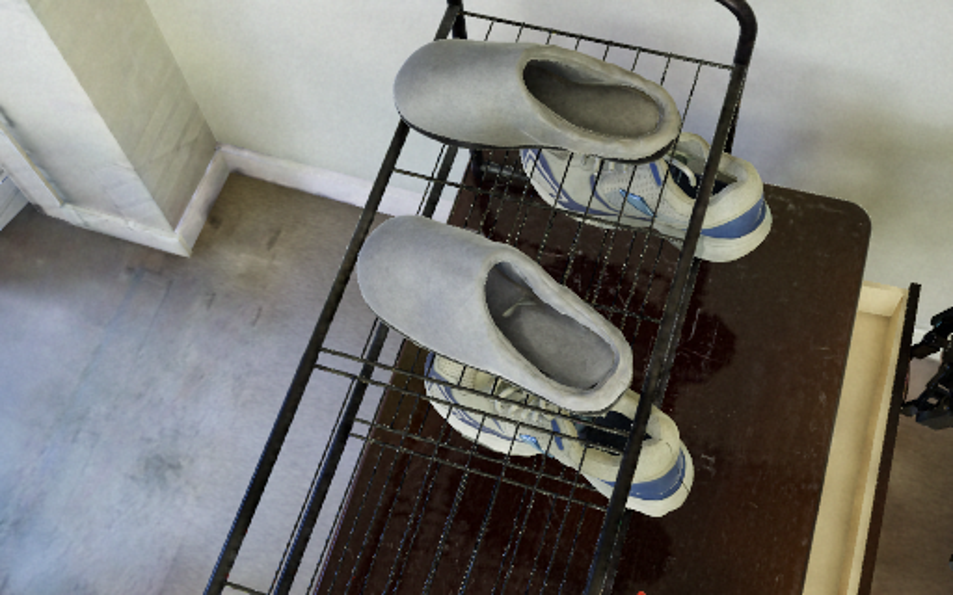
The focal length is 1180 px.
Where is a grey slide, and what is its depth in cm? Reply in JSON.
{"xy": [507, 315], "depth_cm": 98.4}
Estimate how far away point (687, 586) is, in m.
1.220
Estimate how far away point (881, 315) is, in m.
1.459
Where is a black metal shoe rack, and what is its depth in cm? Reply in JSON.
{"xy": [600, 571], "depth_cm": 91.5}
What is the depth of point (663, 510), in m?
1.094
